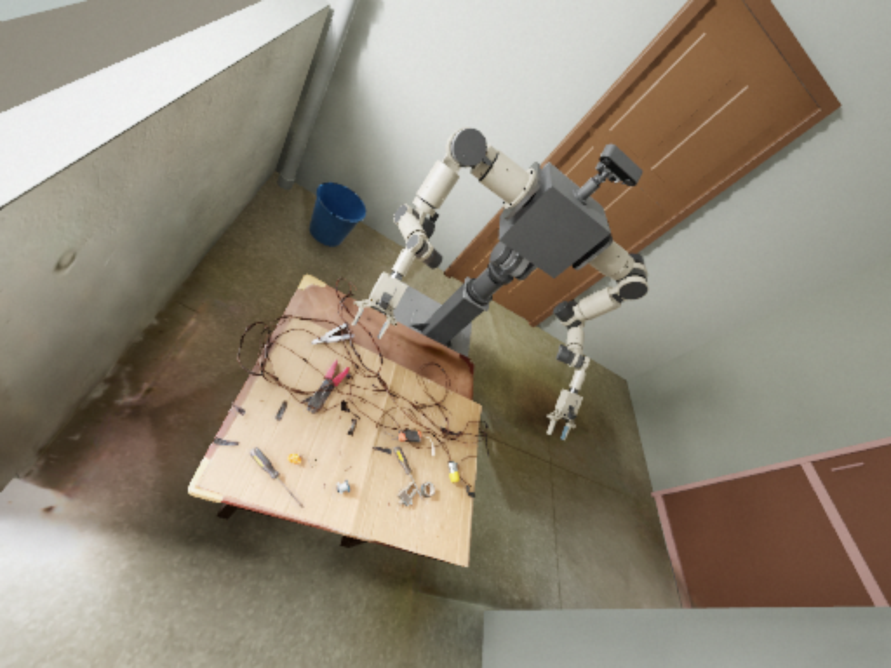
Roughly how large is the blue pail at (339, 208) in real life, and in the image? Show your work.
Physical size ≈ 36.6 cm
Opposite edges: (331, 247), (344, 186)
Size in pixels = sqrt((344 - 331)^2 + (247 - 186)^2) = 62 px
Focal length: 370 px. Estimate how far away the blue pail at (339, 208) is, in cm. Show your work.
Depth = focal length * physical size / size in pixels = 370 * 36.6 / 62 = 218.4 cm
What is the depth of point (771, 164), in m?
2.039
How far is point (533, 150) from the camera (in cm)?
210.8
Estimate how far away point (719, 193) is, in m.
2.189
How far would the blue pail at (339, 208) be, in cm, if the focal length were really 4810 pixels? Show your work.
Depth = focal length * physical size / size in pixels = 4810 * 36.6 / 62 = 2839.5 cm
